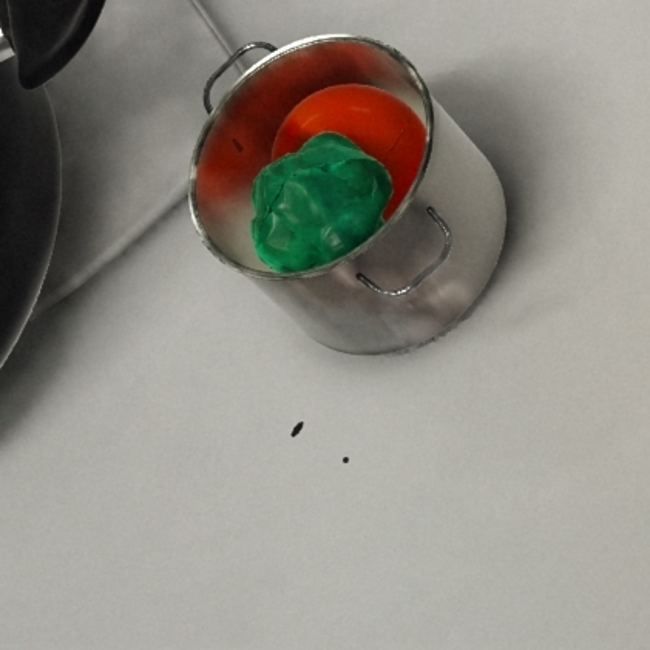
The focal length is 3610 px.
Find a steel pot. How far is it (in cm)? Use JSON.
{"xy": [416, 294], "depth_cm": 122.4}
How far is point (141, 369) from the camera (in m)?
1.31
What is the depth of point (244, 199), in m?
1.28
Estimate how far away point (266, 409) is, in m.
1.27
